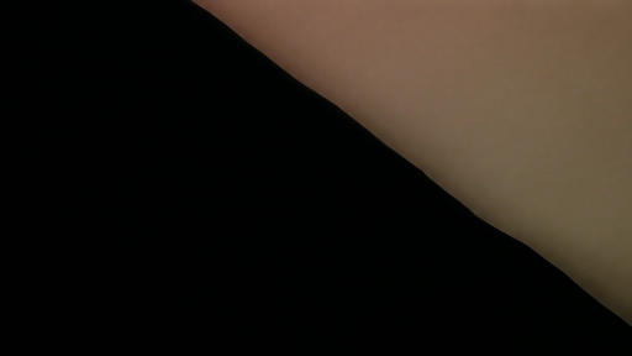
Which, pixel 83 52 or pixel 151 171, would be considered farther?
pixel 83 52

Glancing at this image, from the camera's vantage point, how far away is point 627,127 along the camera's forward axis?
0.534m

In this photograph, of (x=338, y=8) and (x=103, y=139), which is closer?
(x=103, y=139)

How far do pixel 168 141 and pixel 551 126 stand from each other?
9.2 cm

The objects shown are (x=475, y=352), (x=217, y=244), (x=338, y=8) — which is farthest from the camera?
(x=338, y=8)

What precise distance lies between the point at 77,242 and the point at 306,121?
6.5 cm

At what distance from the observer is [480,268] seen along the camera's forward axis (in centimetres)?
49.0

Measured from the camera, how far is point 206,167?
0.521 meters

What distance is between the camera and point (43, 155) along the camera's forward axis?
1.730ft

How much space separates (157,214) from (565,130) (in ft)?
0.333

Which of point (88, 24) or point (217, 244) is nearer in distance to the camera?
point (217, 244)

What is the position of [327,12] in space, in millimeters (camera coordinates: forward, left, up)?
(572, -3, 43)

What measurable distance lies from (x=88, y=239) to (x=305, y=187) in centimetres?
5.1

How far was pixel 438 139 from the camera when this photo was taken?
533 mm

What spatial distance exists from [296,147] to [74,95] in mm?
60

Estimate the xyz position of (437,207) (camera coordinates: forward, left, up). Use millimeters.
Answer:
(507, -28, -7)

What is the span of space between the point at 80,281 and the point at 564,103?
5.11 inches

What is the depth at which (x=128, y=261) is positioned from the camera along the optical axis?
49.9 centimetres

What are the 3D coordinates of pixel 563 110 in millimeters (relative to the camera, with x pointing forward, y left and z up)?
(540, -60, 16)

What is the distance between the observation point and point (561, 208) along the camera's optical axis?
1.684 feet

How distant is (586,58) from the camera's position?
55.5cm

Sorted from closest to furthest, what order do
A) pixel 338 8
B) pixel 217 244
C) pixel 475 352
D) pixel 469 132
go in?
pixel 475 352
pixel 217 244
pixel 469 132
pixel 338 8

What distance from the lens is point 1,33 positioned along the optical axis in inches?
22.17
